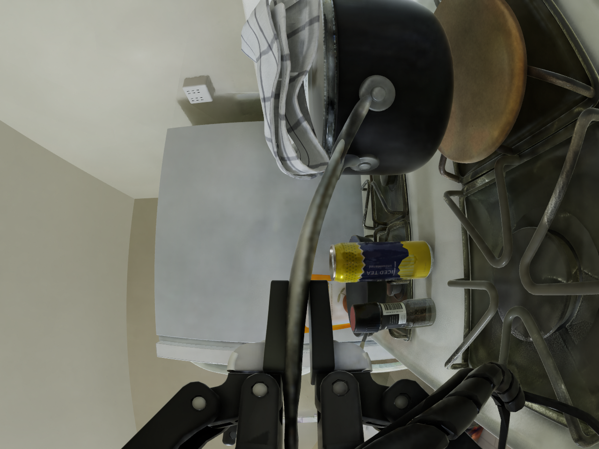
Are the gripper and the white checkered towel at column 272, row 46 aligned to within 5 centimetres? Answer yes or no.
No.
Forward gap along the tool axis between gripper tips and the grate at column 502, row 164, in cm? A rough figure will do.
11 centimetres.
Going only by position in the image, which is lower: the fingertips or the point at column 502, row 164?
The fingertips.
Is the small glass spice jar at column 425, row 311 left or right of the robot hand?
Right.
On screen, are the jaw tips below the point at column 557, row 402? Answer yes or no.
No.
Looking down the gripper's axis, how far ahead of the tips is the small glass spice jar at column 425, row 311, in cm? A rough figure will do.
11 centimetres.
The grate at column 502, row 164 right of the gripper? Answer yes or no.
Yes.
